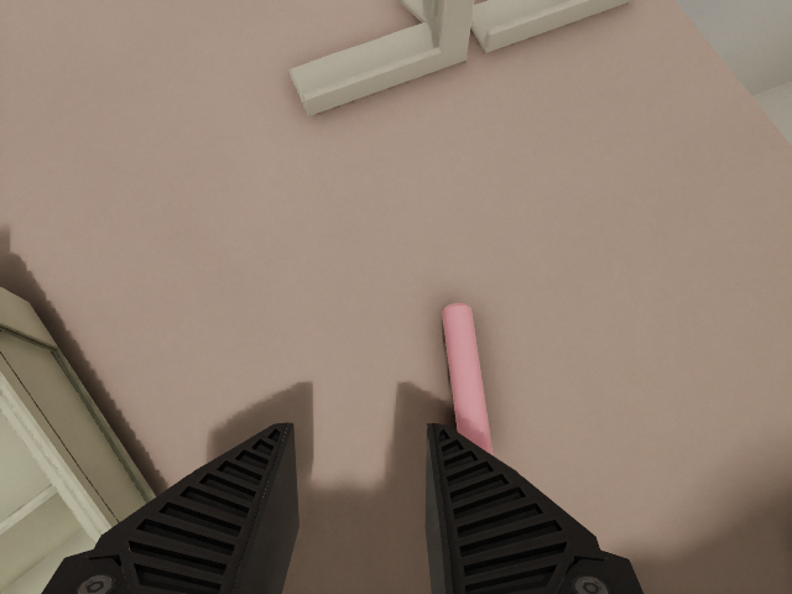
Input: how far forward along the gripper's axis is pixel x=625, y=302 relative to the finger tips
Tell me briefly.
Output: Something like 9.9 centimetres.
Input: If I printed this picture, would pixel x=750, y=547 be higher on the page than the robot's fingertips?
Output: No.
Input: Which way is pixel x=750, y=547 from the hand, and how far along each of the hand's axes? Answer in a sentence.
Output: Move 12.4 centimetres right, 5.9 centimetres down and 4.8 centimetres forward.
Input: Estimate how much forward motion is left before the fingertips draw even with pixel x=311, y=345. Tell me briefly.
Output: Around 9.0 centimetres forward.
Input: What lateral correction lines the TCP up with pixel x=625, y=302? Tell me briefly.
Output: Roughly 9.4 centimetres right for pixel x=625, y=302.
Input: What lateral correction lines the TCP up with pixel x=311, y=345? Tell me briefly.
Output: Roughly 2.3 centimetres left for pixel x=311, y=345.
